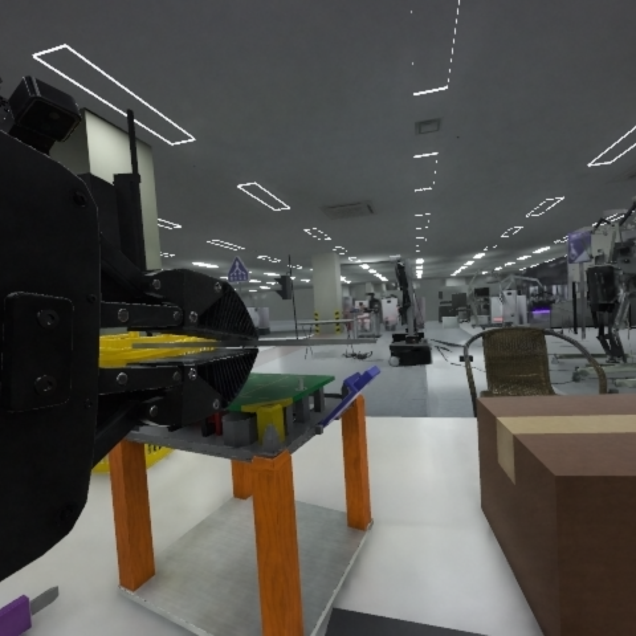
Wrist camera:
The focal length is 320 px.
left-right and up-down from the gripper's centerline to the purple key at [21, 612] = left: 17.1 cm; down: 19.5 cm
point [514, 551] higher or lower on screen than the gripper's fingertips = lower
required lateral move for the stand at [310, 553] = right
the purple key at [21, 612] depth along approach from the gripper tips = 2.2 cm
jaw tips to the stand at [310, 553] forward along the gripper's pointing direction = 9.9 cm
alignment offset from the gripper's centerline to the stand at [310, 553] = right: 2.6 cm; down: 18.6 cm
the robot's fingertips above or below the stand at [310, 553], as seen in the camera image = above
